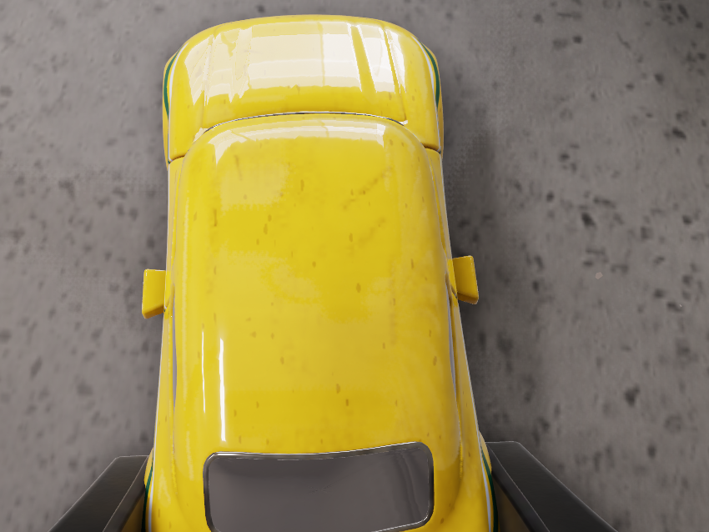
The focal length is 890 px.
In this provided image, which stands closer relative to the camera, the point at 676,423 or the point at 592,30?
the point at 676,423

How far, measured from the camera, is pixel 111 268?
0.486 feet

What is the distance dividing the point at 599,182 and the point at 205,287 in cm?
8.8

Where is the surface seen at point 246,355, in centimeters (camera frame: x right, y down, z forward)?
(-1.2, 1.0, 10.0)

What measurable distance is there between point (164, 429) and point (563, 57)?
11.0cm

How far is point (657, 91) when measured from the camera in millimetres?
173

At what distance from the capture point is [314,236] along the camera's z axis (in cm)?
10.5

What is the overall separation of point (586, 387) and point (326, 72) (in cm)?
6.6

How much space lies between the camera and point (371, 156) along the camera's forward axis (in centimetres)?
11.1

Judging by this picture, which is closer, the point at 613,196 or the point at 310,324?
the point at 310,324

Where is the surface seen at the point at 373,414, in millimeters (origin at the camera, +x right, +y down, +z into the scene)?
(2, 17, 99)

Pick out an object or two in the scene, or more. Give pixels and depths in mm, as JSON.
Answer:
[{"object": "yellow toy car", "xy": [311, 348], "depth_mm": 100}]

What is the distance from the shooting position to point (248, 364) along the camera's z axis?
10.0cm

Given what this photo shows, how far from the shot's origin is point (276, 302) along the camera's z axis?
102 mm

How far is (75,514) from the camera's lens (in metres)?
0.102

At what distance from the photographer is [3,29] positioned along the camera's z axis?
16.7 cm

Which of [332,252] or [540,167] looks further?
[540,167]

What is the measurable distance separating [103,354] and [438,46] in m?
0.086
